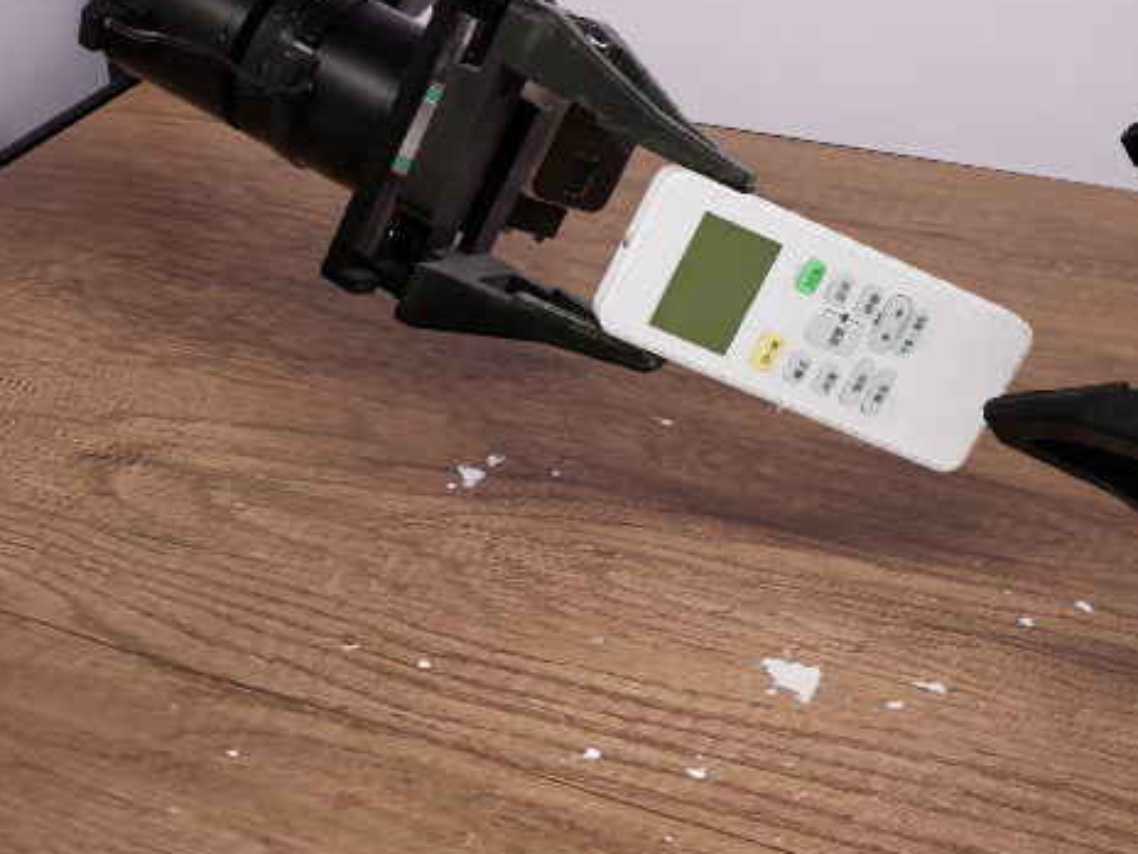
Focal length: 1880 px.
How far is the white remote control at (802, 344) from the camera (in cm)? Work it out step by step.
Real size ≈ 5.4 cm
Endpoints: (778, 404), (847, 238)
Apparent size = √((847 - 778)² + (404 - 238)²) = 180 px
Depth = focal length × real size / apparent size = 1880 × 5.4 / 180 = 56.4 cm
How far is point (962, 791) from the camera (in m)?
0.570
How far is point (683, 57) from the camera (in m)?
1.054
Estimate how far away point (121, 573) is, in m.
0.667
